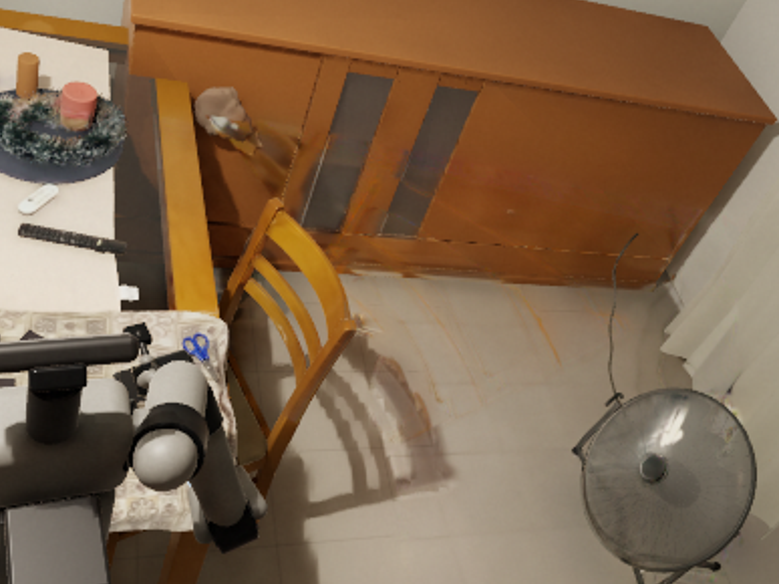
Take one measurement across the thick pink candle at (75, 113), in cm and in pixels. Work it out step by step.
Real size ≈ 12.2 cm
Edges: (73, 130), (81, 82)
Size in pixels = √((81 − 73)² + (130 − 82)²) = 49 px
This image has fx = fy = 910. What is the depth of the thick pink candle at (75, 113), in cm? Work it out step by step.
Distance from the camera = focal length × real size ÷ size in pixels = 910 × 12.2 ÷ 49 = 226.6 cm
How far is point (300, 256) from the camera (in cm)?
216.6
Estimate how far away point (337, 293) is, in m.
2.064
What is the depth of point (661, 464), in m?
2.759
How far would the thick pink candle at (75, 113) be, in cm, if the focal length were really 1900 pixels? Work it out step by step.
Distance from the camera = focal length × real size ÷ size in pixels = 1900 × 12.2 ÷ 49 = 473.1 cm
